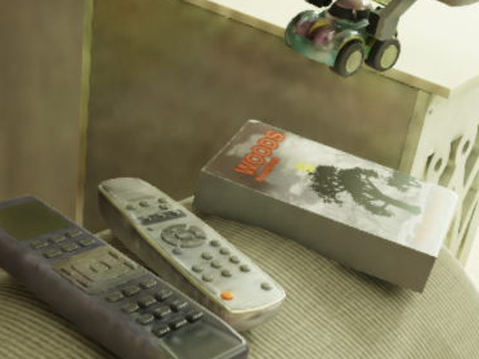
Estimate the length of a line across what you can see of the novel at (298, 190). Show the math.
Real size ≈ 17.0 cm
Opposite edges: (212, 159), (441, 243)
Apparent size = sqrt((441 - 212)^2 + (243 - 159)^2) = 244 px
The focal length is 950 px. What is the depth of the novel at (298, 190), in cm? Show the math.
Depth = focal length * real size / apparent size = 950 * 17.0 / 244 = 66.2 cm
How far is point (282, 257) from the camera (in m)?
0.64
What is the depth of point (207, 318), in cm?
51.9
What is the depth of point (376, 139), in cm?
82.6
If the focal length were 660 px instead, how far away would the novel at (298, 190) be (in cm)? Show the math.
Depth = focal length * real size / apparent size = 660 * 17.0 / 244 = 46.0 cm
